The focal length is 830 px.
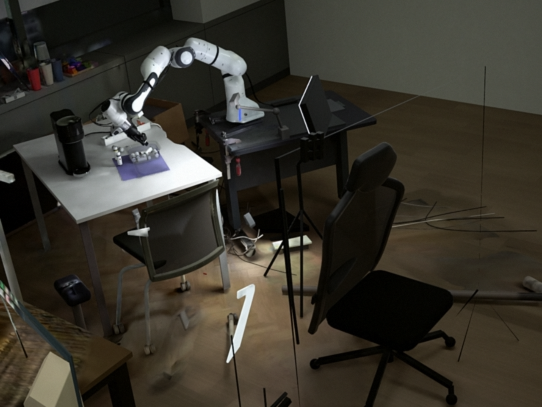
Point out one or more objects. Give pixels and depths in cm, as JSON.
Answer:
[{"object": "black coffee machine", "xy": [75, 158], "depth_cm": 446.7}, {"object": "rectangular panel", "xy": [315, 96], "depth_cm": 409.4}, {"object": "red cup", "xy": [36, 82], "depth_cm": 562.5}, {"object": "clear plastic container", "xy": [147, 163], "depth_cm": 447.2}, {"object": "office chair", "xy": [358, 221], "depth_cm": 372.6}]

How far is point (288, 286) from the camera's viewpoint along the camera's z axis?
10.038ft

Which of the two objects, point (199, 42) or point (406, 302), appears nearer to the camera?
point (406, 302)

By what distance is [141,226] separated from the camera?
13.040 ft

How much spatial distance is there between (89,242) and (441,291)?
1.75 m

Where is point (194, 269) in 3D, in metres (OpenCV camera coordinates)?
(-0.386, 0.333, 4.159)

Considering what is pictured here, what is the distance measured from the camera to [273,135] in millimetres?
4685

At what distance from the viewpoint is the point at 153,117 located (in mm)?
6011

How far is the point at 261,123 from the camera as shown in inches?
190.42

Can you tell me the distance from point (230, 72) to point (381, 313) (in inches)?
66.30

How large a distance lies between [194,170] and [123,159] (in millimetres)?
471

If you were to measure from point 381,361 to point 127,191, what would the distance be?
1.54 m

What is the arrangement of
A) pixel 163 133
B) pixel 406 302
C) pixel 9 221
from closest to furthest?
pixel 406 302
pixel 163 133
pixel 9 221

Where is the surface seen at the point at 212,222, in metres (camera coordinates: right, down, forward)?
(-0.299, 0.097, 4.253)

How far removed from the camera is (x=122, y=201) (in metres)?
4.17

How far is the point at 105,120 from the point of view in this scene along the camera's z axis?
5.20m

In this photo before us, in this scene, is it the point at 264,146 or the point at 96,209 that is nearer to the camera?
the point at 96,209

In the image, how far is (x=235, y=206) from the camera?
5062 millimetres
